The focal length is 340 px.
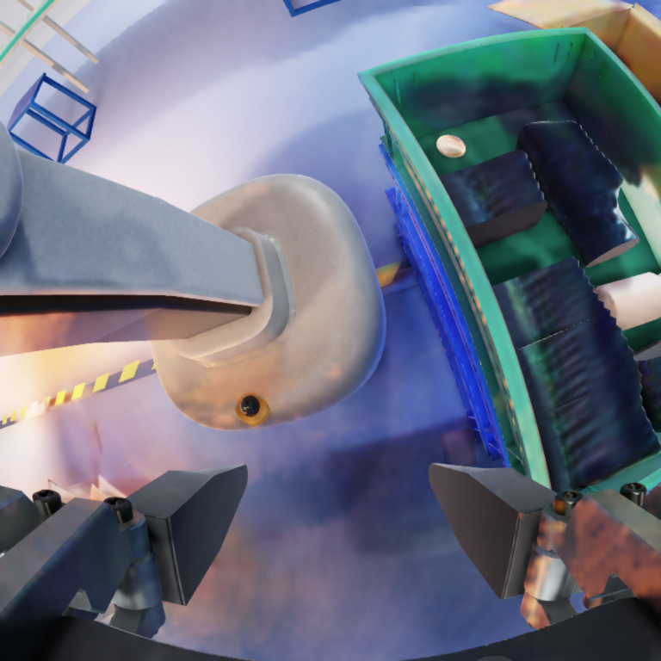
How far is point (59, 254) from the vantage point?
197 millimetres

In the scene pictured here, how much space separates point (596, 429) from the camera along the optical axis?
293 mm

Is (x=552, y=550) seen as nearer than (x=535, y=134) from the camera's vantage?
Yes

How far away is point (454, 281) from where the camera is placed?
46.3 cm

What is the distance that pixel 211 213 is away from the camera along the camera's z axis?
2.373 ft

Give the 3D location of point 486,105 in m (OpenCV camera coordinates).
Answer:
(0.269, -0.387, 0.461)

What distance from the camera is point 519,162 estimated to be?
1.206 ft

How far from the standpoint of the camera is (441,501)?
0.091 m

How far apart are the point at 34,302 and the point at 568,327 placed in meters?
0.518

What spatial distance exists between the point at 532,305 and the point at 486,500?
358 mm

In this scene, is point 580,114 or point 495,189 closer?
point 495,189

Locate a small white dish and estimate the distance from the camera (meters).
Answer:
(454,145), 0.500 meters

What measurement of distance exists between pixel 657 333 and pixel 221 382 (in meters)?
0.799

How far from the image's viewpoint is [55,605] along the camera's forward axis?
0.054ft

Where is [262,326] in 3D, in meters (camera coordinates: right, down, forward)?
(-0.114, -0.006, 0.568)

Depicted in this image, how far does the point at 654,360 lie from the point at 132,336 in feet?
2.313

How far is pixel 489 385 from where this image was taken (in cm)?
43.3

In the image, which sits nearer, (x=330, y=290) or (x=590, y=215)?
(x=590, y=215)
